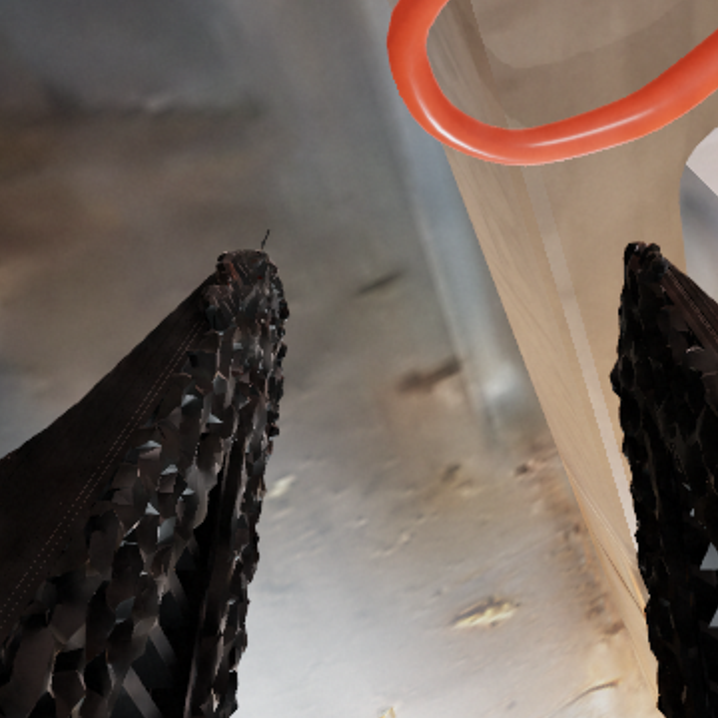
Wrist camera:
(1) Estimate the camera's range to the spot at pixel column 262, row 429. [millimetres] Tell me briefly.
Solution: Around 96 mm.
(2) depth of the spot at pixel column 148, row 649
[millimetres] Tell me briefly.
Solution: Approximately 80 mm.
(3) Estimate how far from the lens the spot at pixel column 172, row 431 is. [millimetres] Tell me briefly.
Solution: About 69 mm from the camera.
